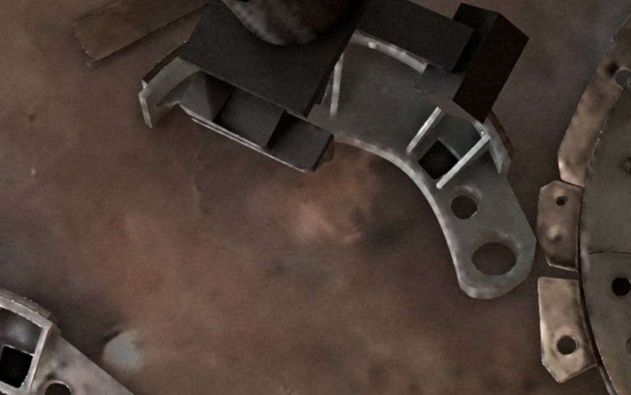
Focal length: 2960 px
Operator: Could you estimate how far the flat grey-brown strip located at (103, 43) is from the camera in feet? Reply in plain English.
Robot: Depth: 5 feet.
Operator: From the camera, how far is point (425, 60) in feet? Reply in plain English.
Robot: That's 4 feet.
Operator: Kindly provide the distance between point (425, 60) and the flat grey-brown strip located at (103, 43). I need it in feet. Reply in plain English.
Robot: That's roughly 1 foot.
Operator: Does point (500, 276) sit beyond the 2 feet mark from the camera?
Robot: yes
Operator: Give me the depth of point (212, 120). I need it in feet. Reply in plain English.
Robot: Depth: 4 feet.
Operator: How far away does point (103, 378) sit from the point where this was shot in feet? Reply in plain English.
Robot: Somewhere near 5 feet.
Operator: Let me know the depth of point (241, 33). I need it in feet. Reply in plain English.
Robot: Looks like 4 feet.
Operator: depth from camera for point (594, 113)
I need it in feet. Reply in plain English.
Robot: Estimated at 5 feet.
